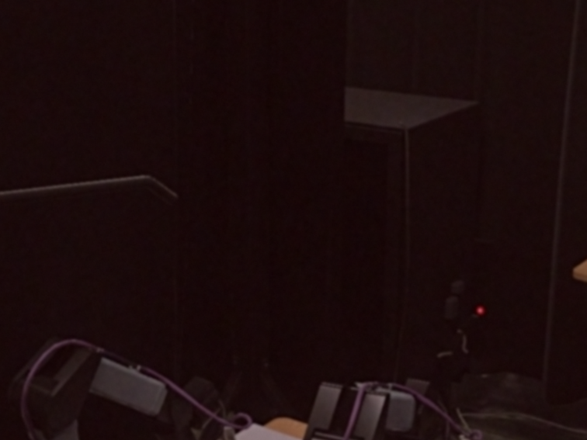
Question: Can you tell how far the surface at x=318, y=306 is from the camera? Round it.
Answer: 3.2 m.

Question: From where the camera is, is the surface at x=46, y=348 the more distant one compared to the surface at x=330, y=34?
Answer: Nope.

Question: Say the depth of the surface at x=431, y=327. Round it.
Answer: 3.6 m.

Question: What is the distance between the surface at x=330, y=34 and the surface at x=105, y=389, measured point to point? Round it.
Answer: 1.6 m.

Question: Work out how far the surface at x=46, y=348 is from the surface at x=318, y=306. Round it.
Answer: 1.7 m.

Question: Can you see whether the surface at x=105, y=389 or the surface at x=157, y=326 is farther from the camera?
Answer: The surface at x=157, y=326.

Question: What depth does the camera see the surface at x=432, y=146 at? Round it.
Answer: 3.4 m.

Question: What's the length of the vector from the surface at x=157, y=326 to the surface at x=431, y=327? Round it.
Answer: 1.0 m.

